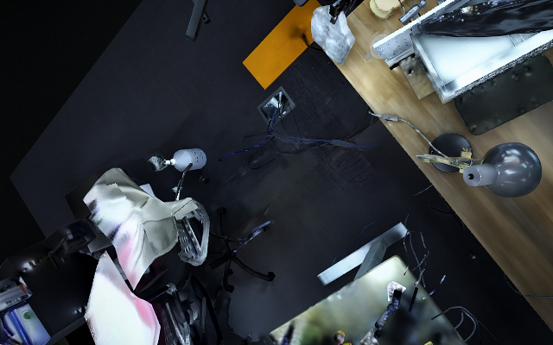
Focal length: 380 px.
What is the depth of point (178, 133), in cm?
281.5
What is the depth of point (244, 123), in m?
2.59
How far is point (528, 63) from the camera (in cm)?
125.1
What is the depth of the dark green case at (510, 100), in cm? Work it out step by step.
True size ≈ 15.6 cm
Endpoints: (498, 76), (519, 116)
Size in the image = √((519 - 498)² + (116 - 76)²) = 45 px
Distance = focal length × true size / size in the image = 380 × 15.6 / 45 = 131.7 cm
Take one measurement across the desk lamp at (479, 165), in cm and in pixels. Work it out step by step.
True size ≈ 36.3 cm
Endpoints: (416, 156), (541, 174)
Size in the image = √((541 - 416)² + (174 - 156)²) = 126 px
